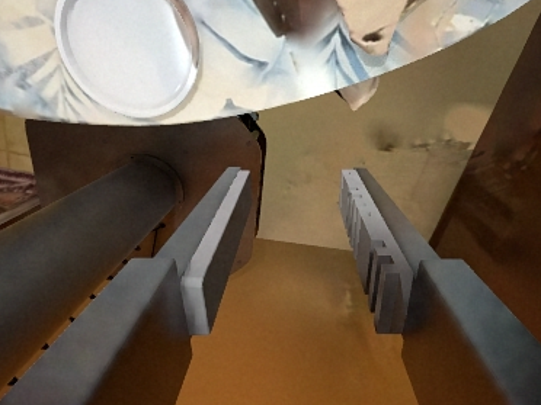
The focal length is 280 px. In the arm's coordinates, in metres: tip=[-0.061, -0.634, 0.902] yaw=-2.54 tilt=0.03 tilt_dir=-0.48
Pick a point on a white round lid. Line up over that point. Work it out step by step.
White round lid: pixel (157, 45)
Where the gripper would land: (300, 82)
Gap right in the image ≈ -0.122 m
Gap up in the image ≈ 0.054 m
Image right, in the arm's axes = (cos(yaw), sin(yaw)) = (cos(-2.54), sin(-2.54)) = (-0.824, -0.566)
Image up, in the arm's axes = (-sin(yaw), cos(yaw)) = (0.566, -0.824)
Move = gap right × image right + gap up × image up = -0.122 × (-0.824, -0.566) + 0.054 × (0.566, -0.824) = (0.131, 0.025) m
Target = tip + move = (-0.061, -0.634) + (0.131, 0.025) = (0.070, -0.609) m
Distance to move = √(0.131² + 0.025²) = 0.133 m
Lined up already (within 0.02 m)? 0.133 ≥ 0.02, so no
